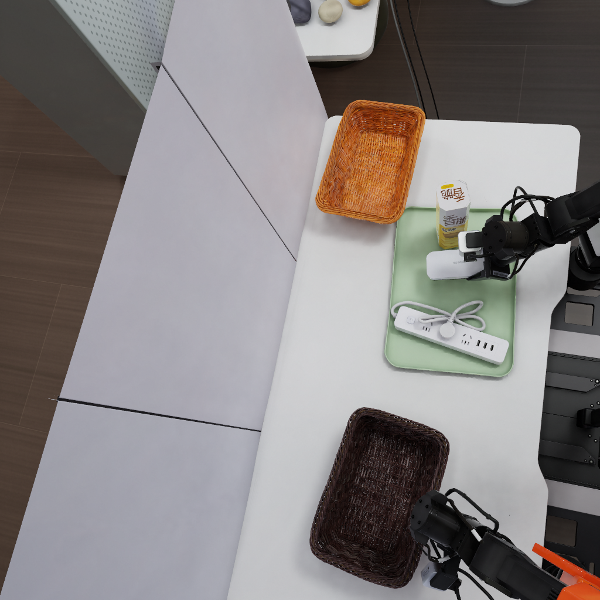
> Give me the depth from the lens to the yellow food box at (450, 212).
The yellow food box at (450, 212) lies at roughly 1.073 m from the camera.
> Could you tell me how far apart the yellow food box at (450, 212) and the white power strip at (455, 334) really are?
Measured point to point, the yellow food box at (450, 212) and the white power strip at (455, 334) are 0.265 m apart.
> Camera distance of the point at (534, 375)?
The scene depth at the point at (534, 375) is 1.151 m.
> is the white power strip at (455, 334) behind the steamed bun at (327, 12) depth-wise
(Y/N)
N
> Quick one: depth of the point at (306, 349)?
Judging by eye, the point at (306, 349) is 1.278 m from the camera.
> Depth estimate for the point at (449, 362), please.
Relative to the camera, the point at (449, 362) sits at a depth of 1.192 m.
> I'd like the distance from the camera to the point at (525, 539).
The point at (525, 539) lies at roughly 1.077 m from the camera.
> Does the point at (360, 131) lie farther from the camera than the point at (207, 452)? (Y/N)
Y
